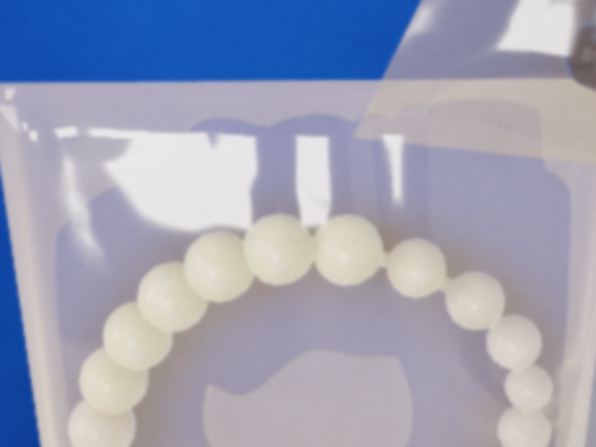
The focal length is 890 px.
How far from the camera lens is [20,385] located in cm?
12.4

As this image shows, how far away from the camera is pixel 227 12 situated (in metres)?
0.10

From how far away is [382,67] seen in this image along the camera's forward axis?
105 mm

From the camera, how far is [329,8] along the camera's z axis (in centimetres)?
10.2

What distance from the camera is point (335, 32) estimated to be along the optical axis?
4.07 inches

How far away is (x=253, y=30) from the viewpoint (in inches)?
4.07

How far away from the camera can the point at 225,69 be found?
0.10 metres

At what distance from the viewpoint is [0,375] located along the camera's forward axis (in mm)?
123

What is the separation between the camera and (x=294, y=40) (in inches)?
4.09

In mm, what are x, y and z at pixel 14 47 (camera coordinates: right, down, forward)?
(-33, -21, 105)
